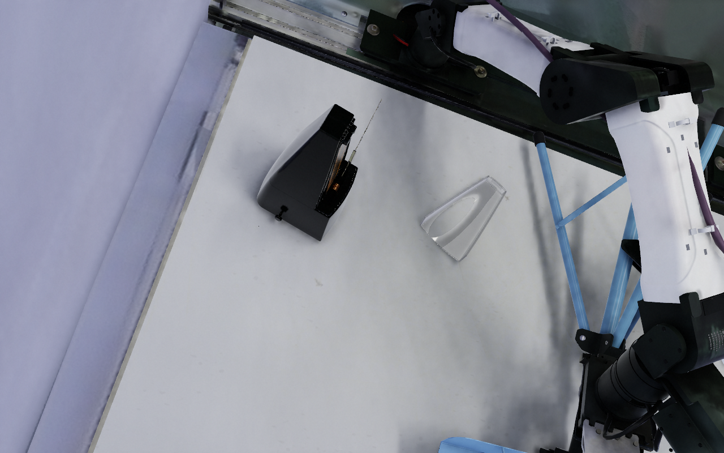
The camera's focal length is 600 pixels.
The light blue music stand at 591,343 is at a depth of 77.2 cm.
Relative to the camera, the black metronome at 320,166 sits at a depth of 64.8 cm.
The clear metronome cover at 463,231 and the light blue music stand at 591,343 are 22.1 cm apart.
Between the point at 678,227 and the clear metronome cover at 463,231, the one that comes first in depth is the point at 678,227.
